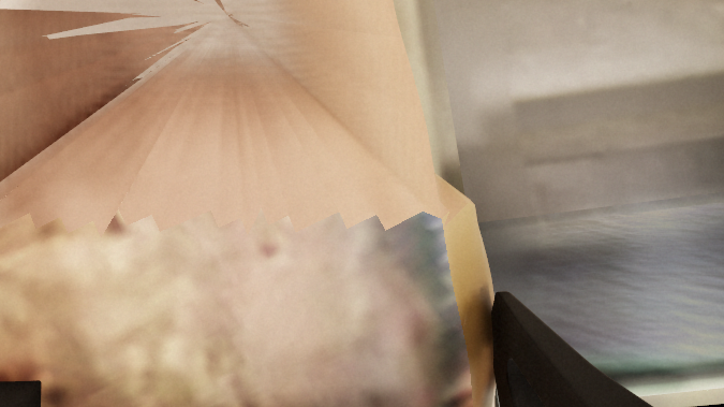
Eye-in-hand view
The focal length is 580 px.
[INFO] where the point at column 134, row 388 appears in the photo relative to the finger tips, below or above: below
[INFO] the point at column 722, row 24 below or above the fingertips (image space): above
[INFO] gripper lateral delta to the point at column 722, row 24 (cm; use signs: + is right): 28
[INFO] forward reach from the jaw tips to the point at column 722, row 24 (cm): 30
